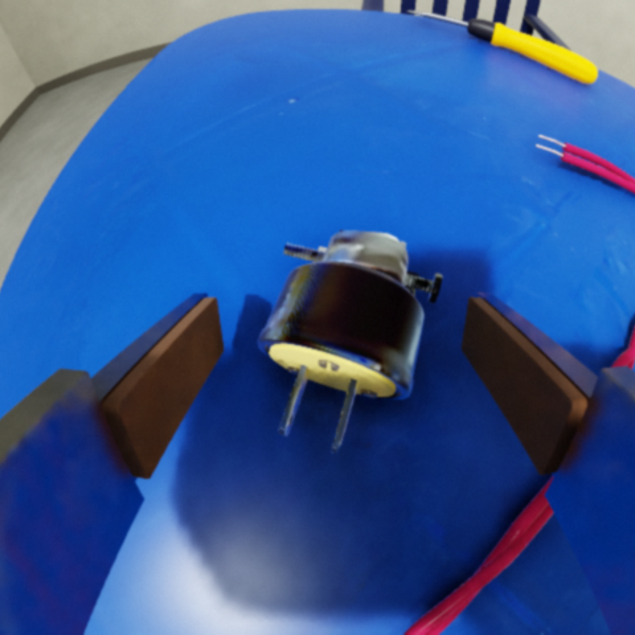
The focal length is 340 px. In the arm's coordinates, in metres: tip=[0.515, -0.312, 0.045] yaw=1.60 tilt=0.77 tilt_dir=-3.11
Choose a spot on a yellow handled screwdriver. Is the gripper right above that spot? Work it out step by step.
Yellow handled screwdriver: at (580, 70)
Going straight down, the gripper lands at: (342, 346)
Offset right in the image ≈ 0.186 m
Offset up in the image ≈ 0.211 m
Image right, in the arm's axes = (cos(yaw), sin(yaw)) = (cos(1.60), sin(1.60)) = (-0.029, 1.000)
Image up, in the arm's axes = (-sin(yaw), cos(yaw)) = (-1.000, -0.029)
Move = offset right × image right + offset up × image up = 0.186 × (-0.029, 1.000) + 0.211 × (-1.000, -0.029) = (-0.216, 0.180) m
Goal = tip + move = (0.515, -0.312) + (-0.216, 0.180) = (0.299, -0.132) m
Length of the move = √((-0.216)² + 0.180²) = 0.281 m
Lined up (within 0.02 m)? 0.281 ≥ 0.02, so no
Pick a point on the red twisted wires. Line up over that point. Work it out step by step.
Red twisted wires: at (625, 181)
Going straight down, the gripper lands at: (342, 346)
Offset right in the image ≈ 0.150 m
Offset up in the image ≈ 0.084 m
Image right, in the arm's axes = (cos(yaw), sin(yaw)) = (cos(1.60), sin(1.60)) = (-0.029, 1.000)
Image up, in the arm's axes = (-sin(yaw), cos(yaw)) = (-1.000, -0.029)
Move = offset right × image right + offset up × image up = 0.150 × (-0.029, 1.000) + 0.084 × (-1.000, -0.029) = (-0.088, 0.148) m
Goal = tip + move = (0.515, -0.312) + (-0.088, 0.148) = (0.427, -0.164) m
Length of the move = √((-0.088)² + 0.148²) = 0.172 m
Lined up to begin with (within 0.02 m)? 0.172 ≥ 0.02, so no
